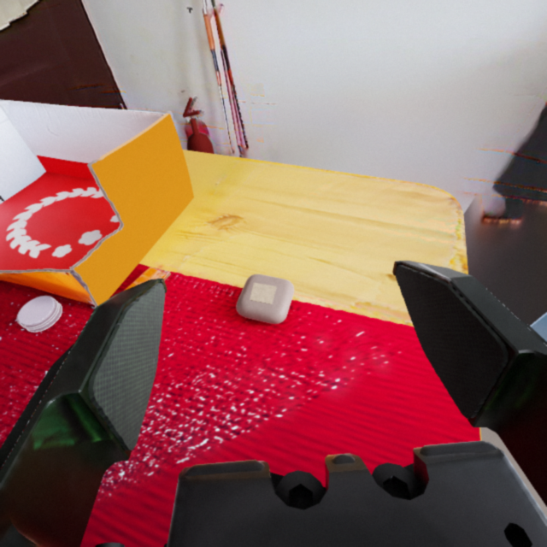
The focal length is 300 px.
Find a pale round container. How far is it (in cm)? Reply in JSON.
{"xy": [44, 312], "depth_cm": 31.3}
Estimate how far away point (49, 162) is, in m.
0.495
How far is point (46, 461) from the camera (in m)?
0.054
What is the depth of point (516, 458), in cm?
6.9
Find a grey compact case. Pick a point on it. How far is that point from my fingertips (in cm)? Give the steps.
Where the fingertips would meet: pixel (282, 277), depth ≈ 11.1 cm
Grey compact case: pixel (275, 305), depth ≈ 29.3 cm
Forward = object depth - fingertip depth = 29.3 - 11.1 = 18.2 cm
Right of the fingertips ≈ -0.1 cm
Down from the fingertips ≈ 3.0 cm
Straight-line distance = √(forward² + right² + down²) = √(18.2² + (-0.1)² + 3.0²) = 18.4 cm
